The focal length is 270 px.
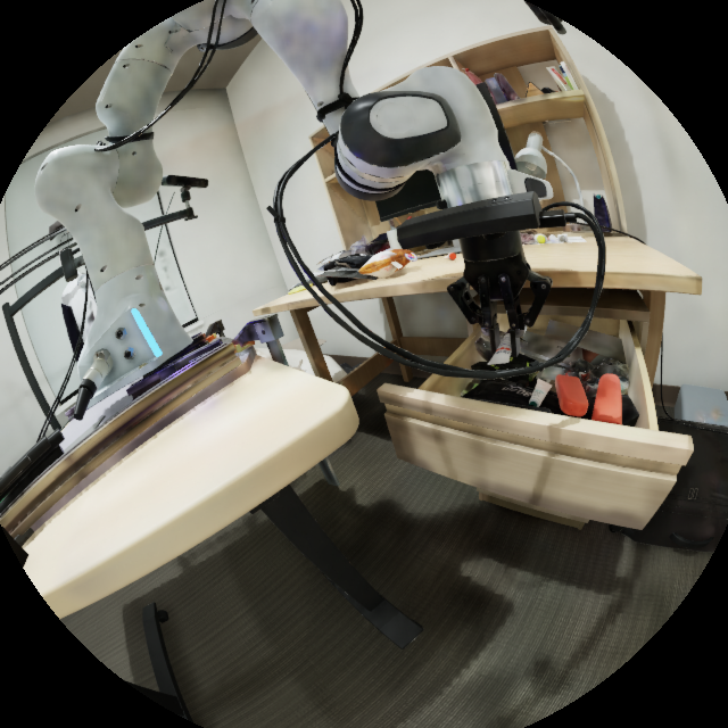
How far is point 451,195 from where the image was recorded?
0.234 meters

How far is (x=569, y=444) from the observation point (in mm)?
201

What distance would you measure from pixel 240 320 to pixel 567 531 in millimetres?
2240

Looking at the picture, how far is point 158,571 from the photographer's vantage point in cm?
73.1

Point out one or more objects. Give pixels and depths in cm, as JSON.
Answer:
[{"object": "open wooden drawer", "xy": [597, 482], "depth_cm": 18.9}, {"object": "white desk lamp", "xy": [534, 162], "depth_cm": 57.4}, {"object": "red orange case", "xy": [565, 393], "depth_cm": 29.2}]

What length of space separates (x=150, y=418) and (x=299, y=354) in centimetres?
145.7

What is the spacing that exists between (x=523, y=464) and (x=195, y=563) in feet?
4.177

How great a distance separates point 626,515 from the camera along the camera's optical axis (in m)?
0.168

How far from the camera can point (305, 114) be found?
3.868 feet

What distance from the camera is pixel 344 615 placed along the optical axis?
558 mm

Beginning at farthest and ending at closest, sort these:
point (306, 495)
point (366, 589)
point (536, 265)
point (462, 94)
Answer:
point (306, 495) → point (366, 589) → point (536, 265) → point (462, 94)

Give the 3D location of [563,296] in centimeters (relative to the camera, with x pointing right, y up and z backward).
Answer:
(39.7, 13.5, -43.3)

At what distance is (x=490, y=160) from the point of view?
195 mm

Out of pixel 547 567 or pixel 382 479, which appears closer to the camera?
pixel 547 567

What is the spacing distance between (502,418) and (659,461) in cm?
17.6

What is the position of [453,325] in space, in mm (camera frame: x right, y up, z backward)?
(469, 200, -1378)

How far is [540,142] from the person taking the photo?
56.4 cm

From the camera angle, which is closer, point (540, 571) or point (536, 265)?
point (536, 265)
